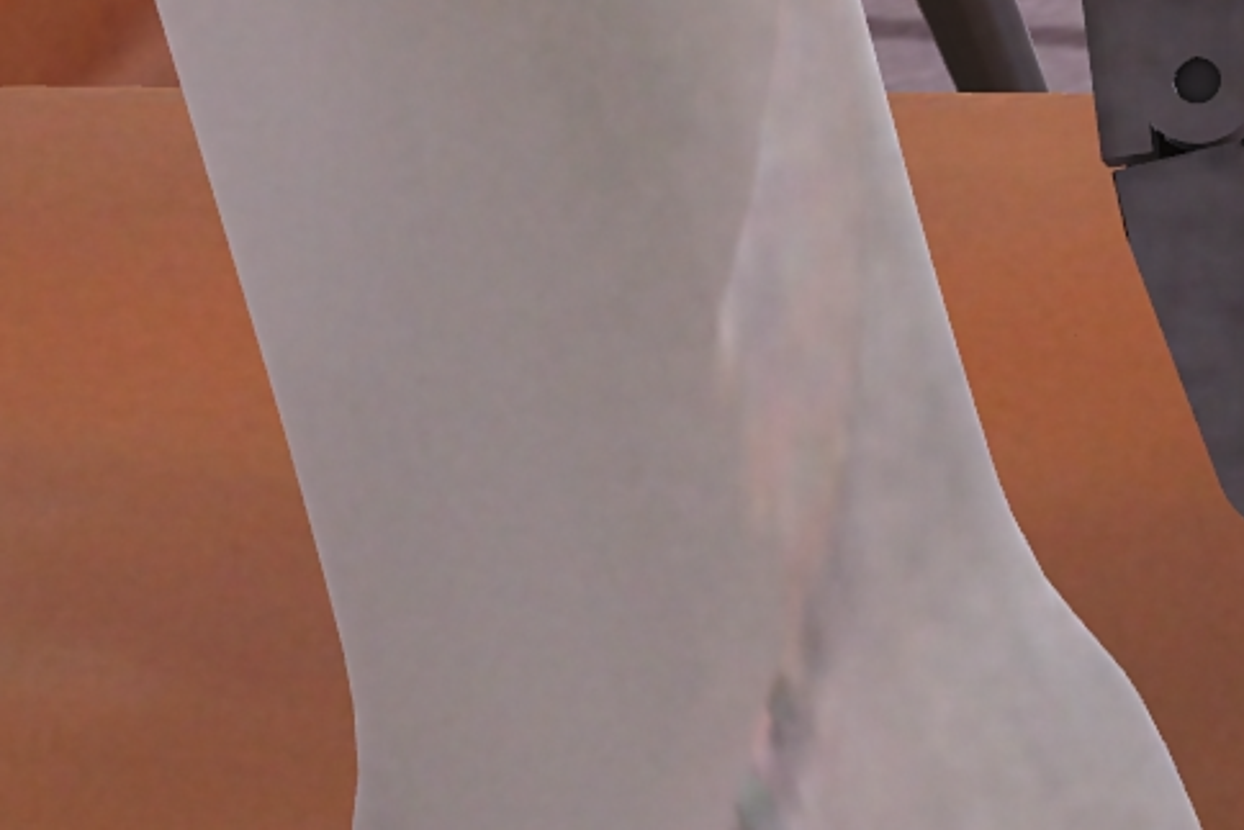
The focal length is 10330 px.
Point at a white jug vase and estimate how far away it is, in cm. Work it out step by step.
Position in the image: (430, 50)
Opposite edges: (262, 350), (896, 134)
Span in the image = √((896 - 262)² + (350 - 134)²) = 670 px
Physical span ≈ 7.7 cm
Depth = focal length × physical span / span in the image = 10330 × 7.7 / 670 = 118.7 cm
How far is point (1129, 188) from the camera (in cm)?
129.7
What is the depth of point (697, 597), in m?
1.18
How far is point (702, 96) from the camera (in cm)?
116.2
